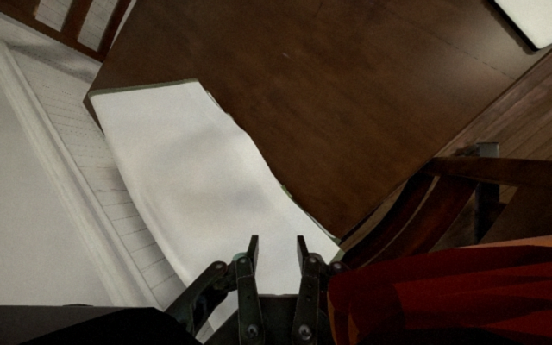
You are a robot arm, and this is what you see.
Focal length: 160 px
If the gripper moves 43 centimeters in the direction it points, is it still short of the surface at 319,128, or not?
A. No B. Yes
A.
The surface at 178,146 - right of the hand or not?
A. No B. Yes
A.
If the gripper were to line up with the surface at 319,128, would it shift left or right?
A. left B. right
B.
In image terms, is the surface at 177,188 left of the end effector?
A. No B. Yes
B.
From where this photo was taken, how far away is the surface at 177,188?
A. 51.6 centimeters B. 29.8 centimeters
B.
How far ahead of your fingertips is the surface at 178,146, counting only the way the gripper faces?
A. 7.9 centimeters B. 36.0 centimeters C. 16.8 centimeters
C.
What's the vertical misalignment between the gripper heading and the surface at 177,188, seen in the wrist cam?
A. up by 3.0 centimeters B. down by 3.0 centimeters
A.
